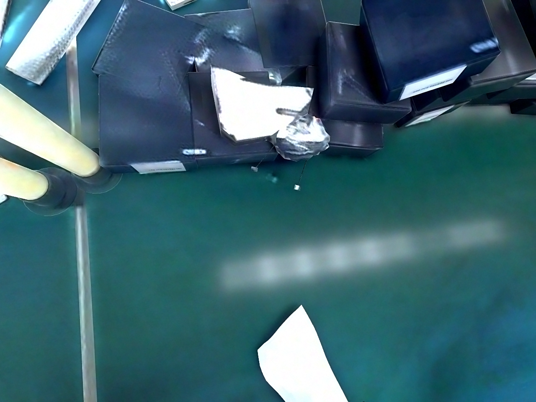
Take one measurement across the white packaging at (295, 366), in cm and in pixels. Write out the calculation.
True size ≈ 7.0 cm
Opposite edges: (266, 380), (324, 353)
Size in the image = √((324 - 266)² + (380 - 353)²) = 64 px
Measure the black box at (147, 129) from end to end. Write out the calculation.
True size ≈ 10.6 cm
Opposite edges: (147, 76), (148, 172)
Size in the image = √((148 - 147)² + (172 - 76)²) = 96 px
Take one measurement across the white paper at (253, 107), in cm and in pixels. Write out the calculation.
True size ≈ 6.4 cm
Opposite edges: (245, 144), (260, 83)
Size in the image = √((260 - 245)² + (144 - 83)²) = 63 px
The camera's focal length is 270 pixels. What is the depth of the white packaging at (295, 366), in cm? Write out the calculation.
Distance from the camera = focal length × true size / size in the image = 270 × 7.0 / 64 = 29.5 cm
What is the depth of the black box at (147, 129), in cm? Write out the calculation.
Distance from the camera = focal length × true size / size in the image = 270 × 10.6 / 96 = 29.8 cm
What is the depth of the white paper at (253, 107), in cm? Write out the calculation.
Distance from the camera = focal length × true size / size in the image = 270 × 6.4 / 63 = 27.4 cm
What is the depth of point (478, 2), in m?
0.24
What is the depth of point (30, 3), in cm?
32.3
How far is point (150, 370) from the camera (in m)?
0.28
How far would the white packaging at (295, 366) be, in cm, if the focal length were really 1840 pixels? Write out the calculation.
Distance from the camera = focal length × true size / size in the image = 1840 × 7.0 / 64 = 201.2 cm
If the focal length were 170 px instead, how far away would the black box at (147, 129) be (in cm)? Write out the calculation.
Distance from the camera = focal length × true size / size in the image = 170 × 10.6 / 96 = 18.8 cm
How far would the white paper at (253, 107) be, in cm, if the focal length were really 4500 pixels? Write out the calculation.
Distance from the camera = focal length × true size / size in the image = 4500 × 6.4 / 63 = 457.1 cm
